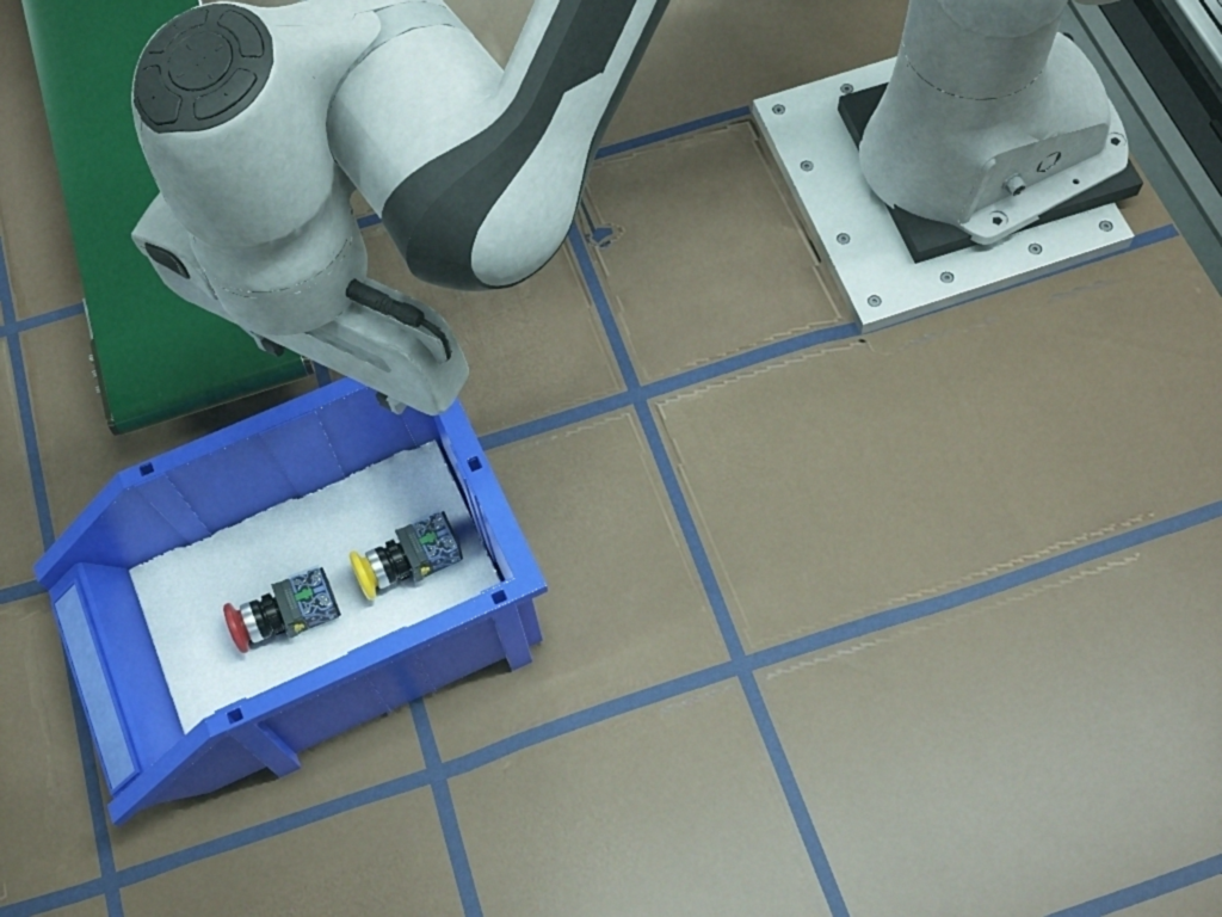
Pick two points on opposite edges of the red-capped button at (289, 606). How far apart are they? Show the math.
Real size ≈ 7.8 cm
Edge pixels: (229, 629), (332, 591)
Apparent size = √((332 - 229)² + (629 - 591)²) = 110 px
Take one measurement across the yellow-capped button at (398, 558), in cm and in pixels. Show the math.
Real size ≈ 7.9 cm
Edge pixels: (357, 577), (455, 533)
Apparent size = √((455 - 357)² + (577 - 533)²) = 107 px
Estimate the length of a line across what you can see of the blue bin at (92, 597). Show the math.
Real size ≈ 34.3 cm
Edge pixels: (74, 677), (504, 497)
Apparent size = √((504 - 74)² + (677 - 497)²) = 466 px
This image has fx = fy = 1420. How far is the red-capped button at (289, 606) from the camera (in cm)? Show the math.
Depth = focal length · real size / apparent size = 1420 · 7.8 / 110 = 100.7 cm
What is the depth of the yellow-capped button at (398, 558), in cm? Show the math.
Depth = focal length · real size / apparent size = 1420 · 7.9 / 107 = 104.8 cm
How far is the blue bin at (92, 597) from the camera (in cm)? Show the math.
Depth = focal length · real size / apparent size = 1420 · 34.3 / 466 = 104.5 cm
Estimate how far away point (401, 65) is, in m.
0.69
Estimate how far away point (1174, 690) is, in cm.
104.1
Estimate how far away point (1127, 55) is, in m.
2.22
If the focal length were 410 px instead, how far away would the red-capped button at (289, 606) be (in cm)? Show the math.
Depth = focal length · real size / apparent size = 410 · 7.8 / 110 = 29.1 cm
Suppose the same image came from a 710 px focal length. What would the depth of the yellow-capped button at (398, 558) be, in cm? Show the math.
Depth = focal length · real size / apparent size = 710 · 7.9 / 107 = 52.4 cm
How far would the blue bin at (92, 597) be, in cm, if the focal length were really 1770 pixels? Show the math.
Depth = focal length · real size / apparent size = 1770 · 34.3 / 466 = 130.3 cm
